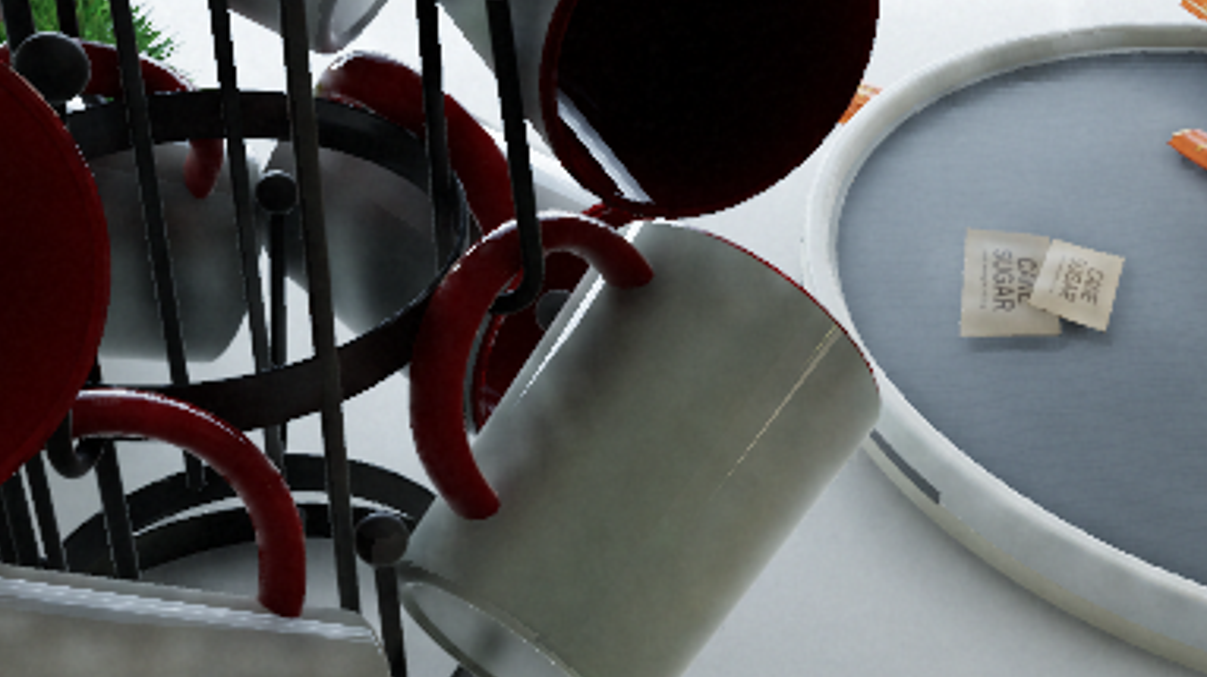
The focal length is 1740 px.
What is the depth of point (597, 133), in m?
0.421
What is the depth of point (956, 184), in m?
0.806
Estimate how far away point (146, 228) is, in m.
0.486
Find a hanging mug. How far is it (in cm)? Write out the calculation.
Location: (675, 432)
Opposite edges: (434, 644), (741, 246)
Apparent size = sqrt((741 - 434)**2 + (644 - 246)**2) = 503 px
Real size ~ 13.0 cm
Distance = focal length * real size / apparent size = 1740 * 13.0 / 503 = 45.0 cm
